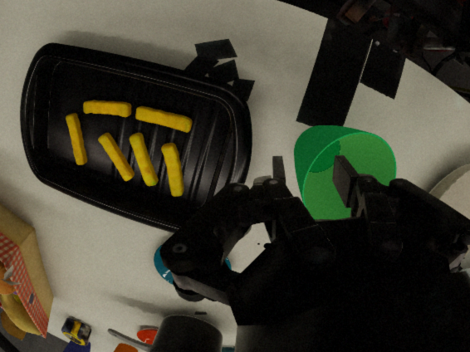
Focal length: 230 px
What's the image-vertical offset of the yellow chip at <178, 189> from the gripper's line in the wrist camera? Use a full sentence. On the wrist cam picture, the yellow chip at <178, 189> is away from where the fingers aim, vertically, by 4.1 cm down.
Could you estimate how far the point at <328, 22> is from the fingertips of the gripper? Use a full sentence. The straight-line distance between the gripper tips and the point at <328, 22> is 13.8 cm.
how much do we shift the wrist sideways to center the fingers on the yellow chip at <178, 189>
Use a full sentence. To be in line with the yellow chip at <178, 189>, the fingertips should slide 11.4 cm to the left.
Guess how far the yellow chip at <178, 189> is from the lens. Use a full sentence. The distance between the lens and the yellow chip at <178, 189> is 21.4 cm.
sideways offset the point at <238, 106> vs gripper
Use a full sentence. Relative to the jaws, the side-to-side position of the point at <238, 106> is 5.3 cm to the left.
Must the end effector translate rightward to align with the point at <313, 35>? Yes
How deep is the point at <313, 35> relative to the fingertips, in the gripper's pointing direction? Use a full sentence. The gripper's remaining advance to be level with the point at <313, 35> is 6.7 cm.
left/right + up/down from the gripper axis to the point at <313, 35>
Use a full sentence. Move the gripper 1.2 cm to the right and 10.2 cm up.
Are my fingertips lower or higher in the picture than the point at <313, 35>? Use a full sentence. In the picture, the fingertips appear lower than the point at <313, 35>.
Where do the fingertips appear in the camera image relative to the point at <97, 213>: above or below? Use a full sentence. The fingertips appear above the point at <97, 213> in the camera image.
